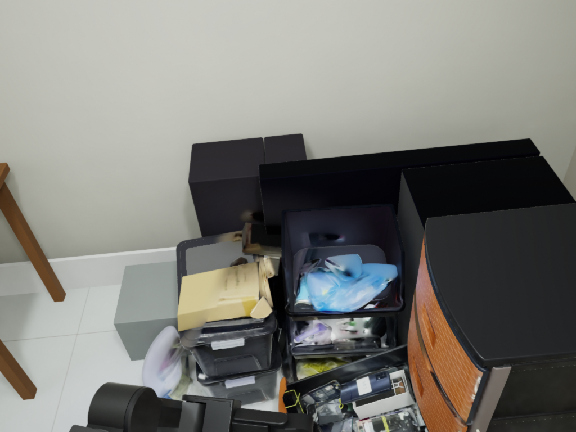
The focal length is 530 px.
The blue bag seen at (337, 301) sits 1.65 meters from the camera.
Measured point to point, the white box seen at (384, 404) and the cardboard box seen at (224, 294) are 0.60 meters apart.
End to end, the cardboard box seen at (224, 294) spans about 0.25 meters.
The width of the cardboard box seen at (224, 294) is 0.17 meters.
